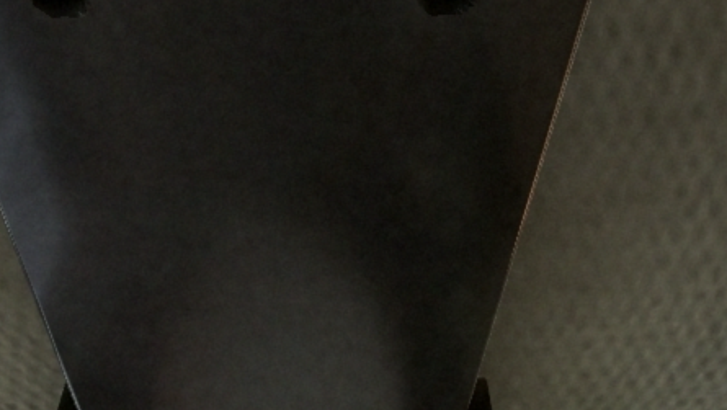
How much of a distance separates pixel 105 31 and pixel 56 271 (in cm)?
2.9

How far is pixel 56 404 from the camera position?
122 millimetres

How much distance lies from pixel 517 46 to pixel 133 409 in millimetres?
62

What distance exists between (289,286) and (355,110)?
2.2 cm

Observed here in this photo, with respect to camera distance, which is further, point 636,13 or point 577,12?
point 636,13

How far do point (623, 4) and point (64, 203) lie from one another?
65mm

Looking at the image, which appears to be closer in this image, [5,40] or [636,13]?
[5,40]

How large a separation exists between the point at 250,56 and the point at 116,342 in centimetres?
4.0

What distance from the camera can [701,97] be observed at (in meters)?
0.100

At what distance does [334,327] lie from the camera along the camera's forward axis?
0.272 ft

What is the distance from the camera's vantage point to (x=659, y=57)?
9.8 centimetres

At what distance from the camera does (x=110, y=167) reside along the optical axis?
0.066 metres

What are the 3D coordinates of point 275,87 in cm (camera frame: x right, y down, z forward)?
(-0.7, -0.9, 6.1)

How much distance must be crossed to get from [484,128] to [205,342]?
37mm

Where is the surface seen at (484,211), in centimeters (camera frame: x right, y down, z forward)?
(1.1, 0.1, 7.4)

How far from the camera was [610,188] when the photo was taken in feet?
0.342

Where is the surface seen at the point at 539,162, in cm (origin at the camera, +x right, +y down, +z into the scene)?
(1.5, -0.4, 7.1)

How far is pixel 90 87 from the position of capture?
6.1 centimetres

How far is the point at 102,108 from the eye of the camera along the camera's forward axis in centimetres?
6.2

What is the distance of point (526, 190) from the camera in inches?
2.89
